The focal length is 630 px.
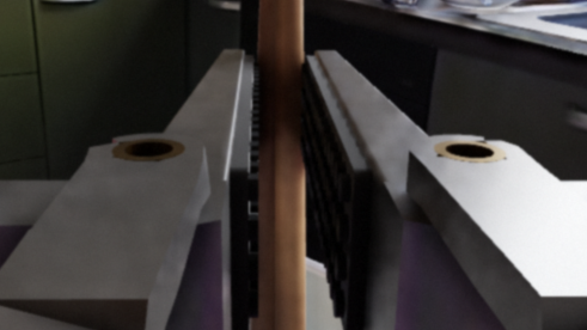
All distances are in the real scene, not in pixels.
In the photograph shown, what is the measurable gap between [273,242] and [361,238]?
7.3 centimetres

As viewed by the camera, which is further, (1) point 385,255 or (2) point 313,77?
(2) point 313,77

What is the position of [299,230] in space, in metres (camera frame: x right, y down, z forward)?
(0.001, 0.014, 0.138)

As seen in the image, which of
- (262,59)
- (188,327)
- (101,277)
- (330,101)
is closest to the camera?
(101,277)

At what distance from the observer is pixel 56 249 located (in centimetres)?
3.5

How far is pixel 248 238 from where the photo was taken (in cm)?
6.7

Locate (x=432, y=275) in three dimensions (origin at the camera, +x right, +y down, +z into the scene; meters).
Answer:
(0.011, 0.009, 0.052)

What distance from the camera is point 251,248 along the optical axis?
0.074 metres

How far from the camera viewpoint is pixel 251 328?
144 mm

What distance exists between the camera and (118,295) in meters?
0.031

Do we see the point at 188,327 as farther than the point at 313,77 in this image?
No

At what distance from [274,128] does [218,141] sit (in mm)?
63

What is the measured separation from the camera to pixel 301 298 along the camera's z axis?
0.466ft

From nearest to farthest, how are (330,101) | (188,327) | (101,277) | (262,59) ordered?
(101,277), (188,327), (330,101), (262,59)

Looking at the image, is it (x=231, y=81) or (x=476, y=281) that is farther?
(x=231, y=81)

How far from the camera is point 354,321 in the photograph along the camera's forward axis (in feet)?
0.232

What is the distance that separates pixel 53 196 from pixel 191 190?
0.017 m

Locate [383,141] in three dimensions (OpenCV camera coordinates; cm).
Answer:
(1.0, -0.3, 7.2)

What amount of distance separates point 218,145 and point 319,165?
2.5 centimetres

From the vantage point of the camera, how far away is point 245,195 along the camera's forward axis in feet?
0.214

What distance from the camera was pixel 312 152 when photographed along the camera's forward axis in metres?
0.107

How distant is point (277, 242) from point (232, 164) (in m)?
0.074

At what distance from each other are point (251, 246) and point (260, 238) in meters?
0.066
